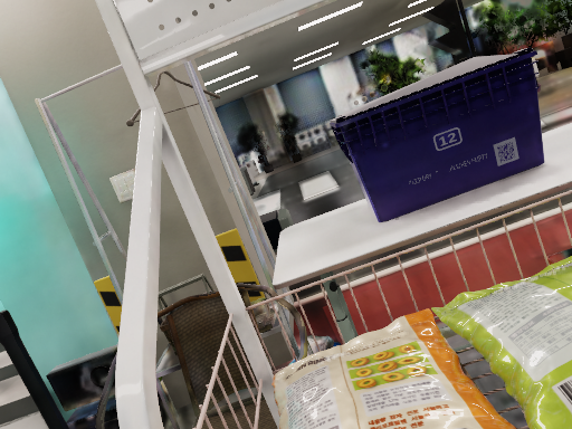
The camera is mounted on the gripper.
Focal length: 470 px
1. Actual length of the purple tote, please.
0.52 metres
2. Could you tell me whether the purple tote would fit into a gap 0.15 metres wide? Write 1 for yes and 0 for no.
0
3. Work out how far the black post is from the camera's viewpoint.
1.74 metres
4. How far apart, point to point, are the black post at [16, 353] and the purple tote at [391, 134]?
1.55 metres
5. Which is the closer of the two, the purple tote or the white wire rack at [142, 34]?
the white wire rack
